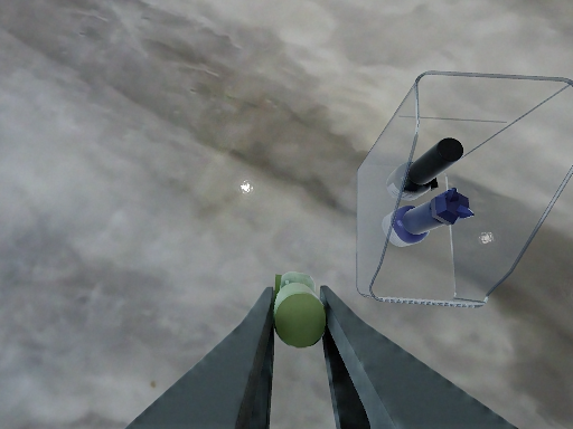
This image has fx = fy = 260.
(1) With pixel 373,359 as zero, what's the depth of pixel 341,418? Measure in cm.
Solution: 2.3
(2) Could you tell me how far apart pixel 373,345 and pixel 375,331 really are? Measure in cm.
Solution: 0.8
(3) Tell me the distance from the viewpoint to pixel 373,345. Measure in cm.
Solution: 6.4
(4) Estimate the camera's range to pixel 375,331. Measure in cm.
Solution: 7.1
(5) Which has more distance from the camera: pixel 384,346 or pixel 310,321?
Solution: pixel 310,321
